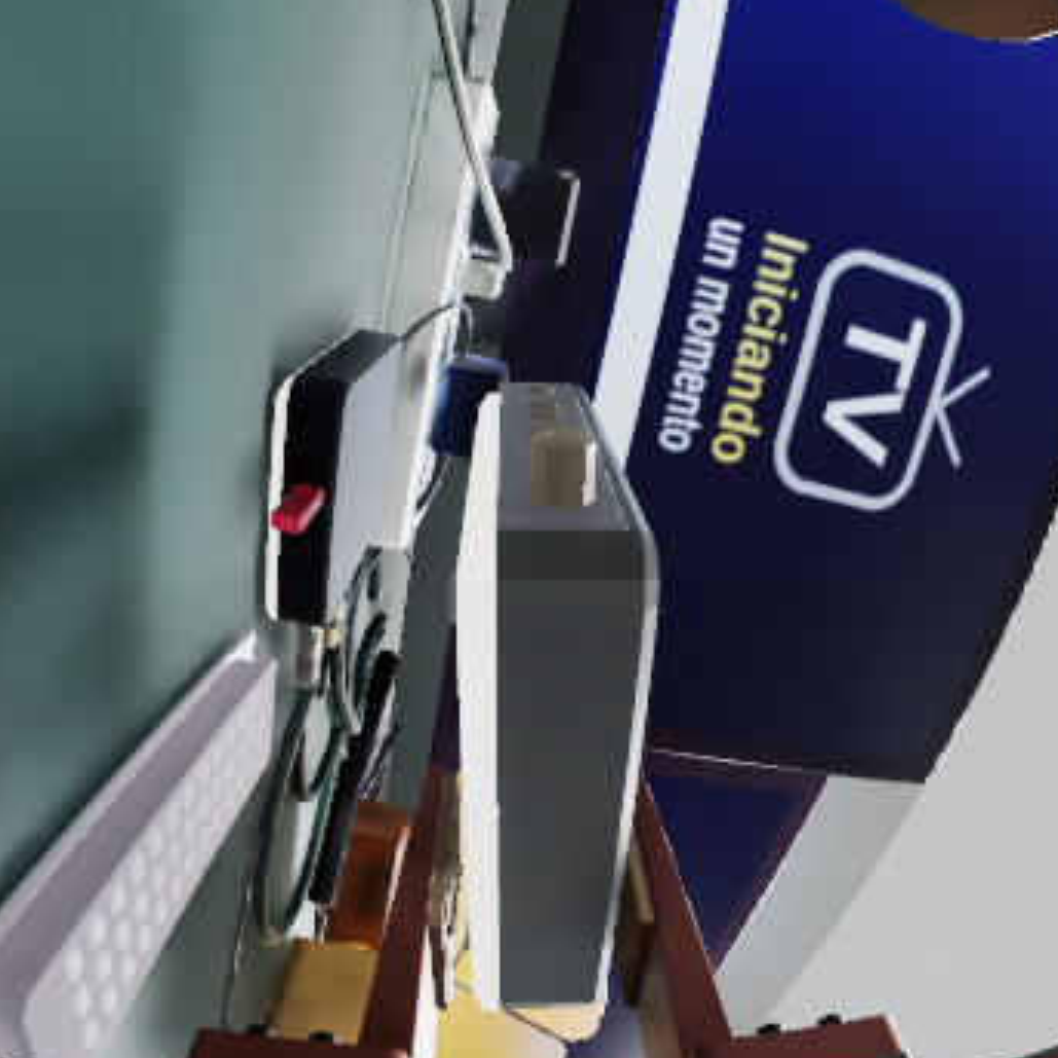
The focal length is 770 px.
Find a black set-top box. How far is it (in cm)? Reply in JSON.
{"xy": [347, 445], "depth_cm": 27.5}
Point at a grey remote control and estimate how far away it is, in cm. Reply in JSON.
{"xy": [75, 954], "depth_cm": 12.3}
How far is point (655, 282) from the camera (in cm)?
48.9
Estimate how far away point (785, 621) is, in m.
0.597
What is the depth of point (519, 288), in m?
0.498
